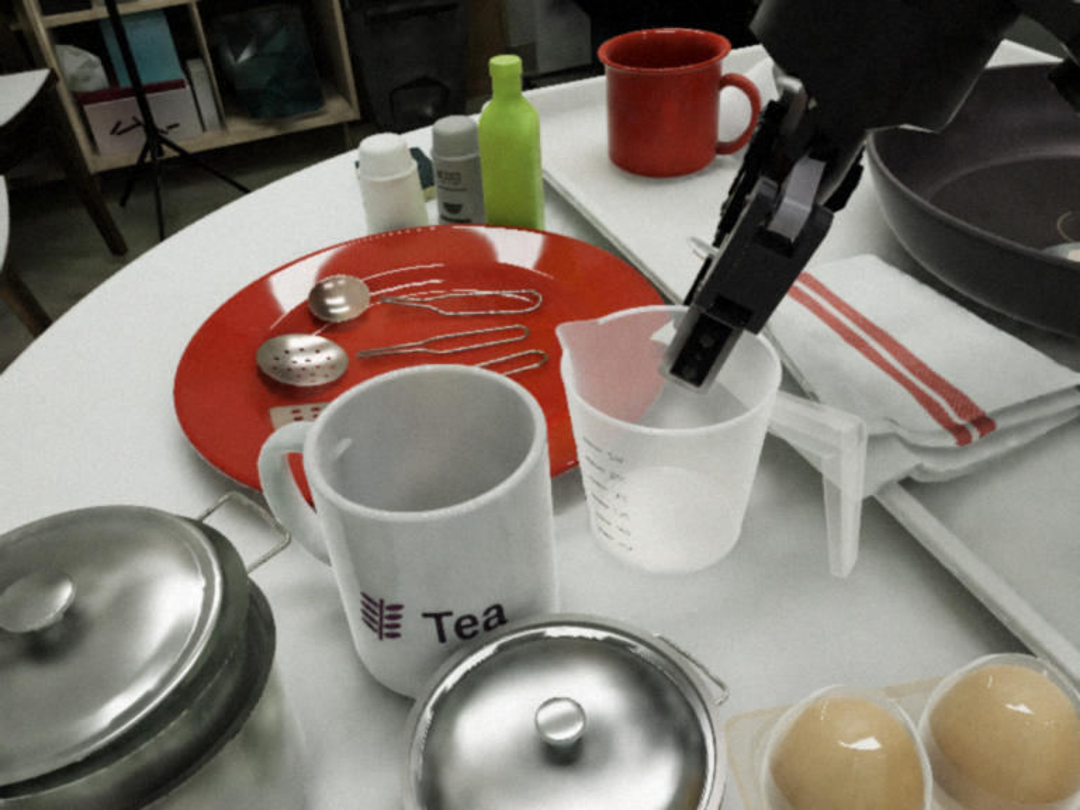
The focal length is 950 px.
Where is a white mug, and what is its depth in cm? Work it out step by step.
Position in the image: (412, 476)
Endpoints: (361, 384), (505, 624)
Apparent size = √((505 - 361)² + (624 - 384)²) = 280 px
Real size ≈ 10.0 cm
Distance = focal length × real size / apparent size = 950 × 10.0 / 280 = 33.9 cm
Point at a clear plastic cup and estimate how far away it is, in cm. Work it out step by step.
Position in the image: (636, 463)
Endpoints: (575, 438), (866, 443)
Apparent size = √((866 - 575)² + (443 - 438)²) = 291 px
Real size ≈ 10.4 cm
Distance = focal length × real size / apparent size = 950 × 10.4 / 291 = 34.0 cm
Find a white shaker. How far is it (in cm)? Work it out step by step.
Position in the image: (387, 187)
Endpoints: (360, 187), (418, 177)
Apparent size = √((418 - 360)² + (187 - 177)²) = 59 px
Real size ≈ 3.7 cm
Distance = focal length × real size / apparent size = 950 × 3.7 / 59 = 59.6 cm
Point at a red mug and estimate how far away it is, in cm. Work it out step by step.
Position in the image: (682, 111)
Endpoints: (606, 109), (759, 94)
Apparent size = √((759 - 606)² + (109 - 94)²) = 154 px
Real size ≈ 10.5 cm
Distance = focal length × real size / apparent size = 950 × 10.5 / 154 = 64.8 cm
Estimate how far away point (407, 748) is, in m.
0.290
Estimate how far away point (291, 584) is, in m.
0.397
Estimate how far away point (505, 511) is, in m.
0.300
